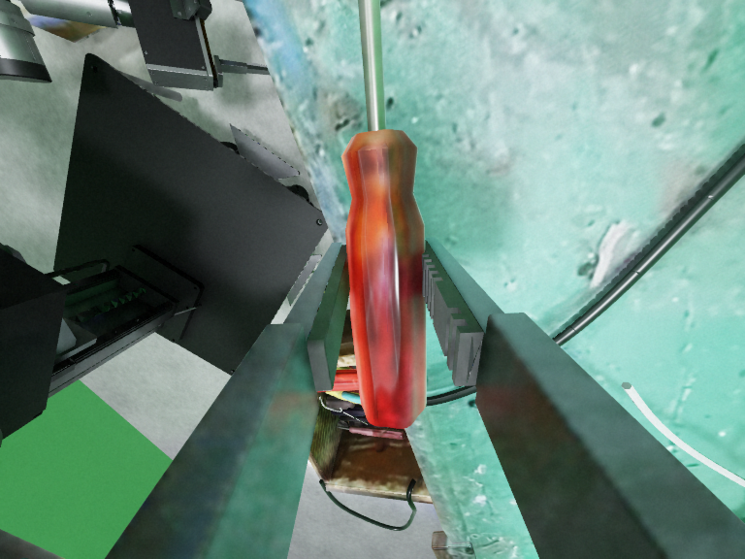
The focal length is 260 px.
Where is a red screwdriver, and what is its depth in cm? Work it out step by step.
Location: (395, 269)
Edges: (348, 216), (420, 212)
Apparent span = sqrt((420 - 348)**2 + (216 - 212)**2) = 72 px
Real span ~ 2.1 cm
Depth = focal length * real span / apparent span = 260 * 2.1 / 72 = 7.6 cm
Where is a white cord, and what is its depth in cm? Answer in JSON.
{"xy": [649, 413], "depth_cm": 10.4}
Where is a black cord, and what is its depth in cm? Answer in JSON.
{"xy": [730, 180], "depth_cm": 10.6}
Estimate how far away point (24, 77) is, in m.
0.316
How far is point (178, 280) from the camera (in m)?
0.582
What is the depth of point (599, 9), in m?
0.096
